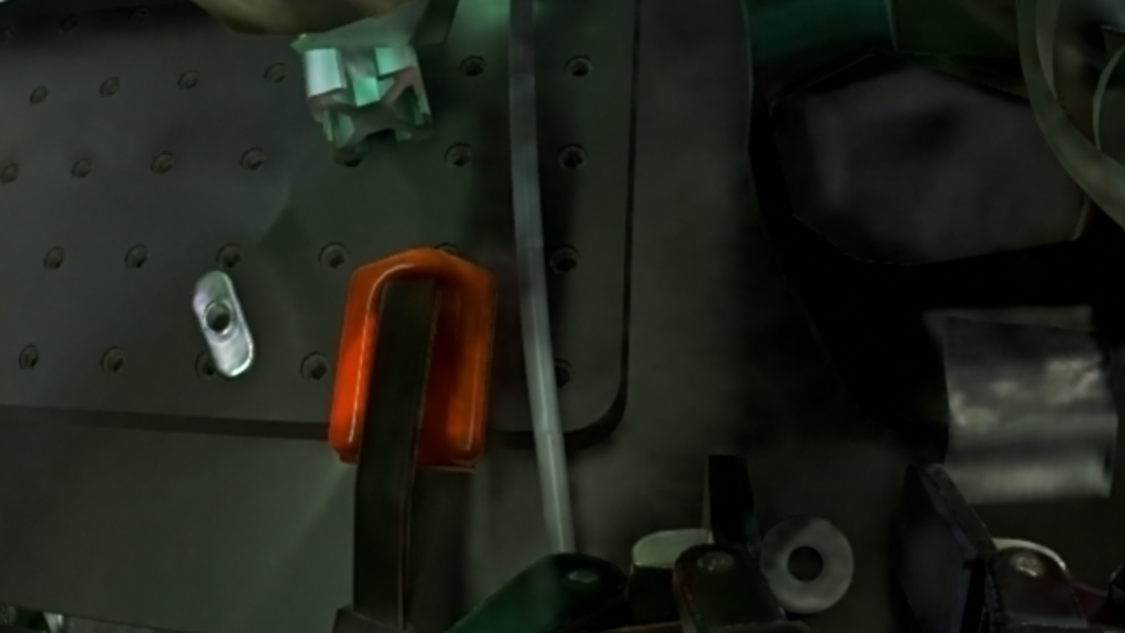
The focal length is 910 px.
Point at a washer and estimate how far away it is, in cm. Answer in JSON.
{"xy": [837, 584], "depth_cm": 17.4}
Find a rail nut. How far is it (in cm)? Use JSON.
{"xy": [236, 341], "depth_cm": 17.5}
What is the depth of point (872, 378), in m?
0.185
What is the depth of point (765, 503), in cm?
18.3
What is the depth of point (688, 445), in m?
0.187
